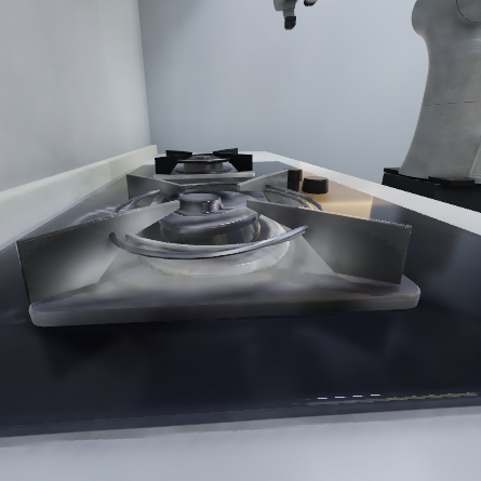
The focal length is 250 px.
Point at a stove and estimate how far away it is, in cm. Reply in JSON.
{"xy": [332, 239], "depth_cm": 16.0}
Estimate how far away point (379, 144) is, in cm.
130.3
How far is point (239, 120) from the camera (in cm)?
123.3
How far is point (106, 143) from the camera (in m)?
0.63
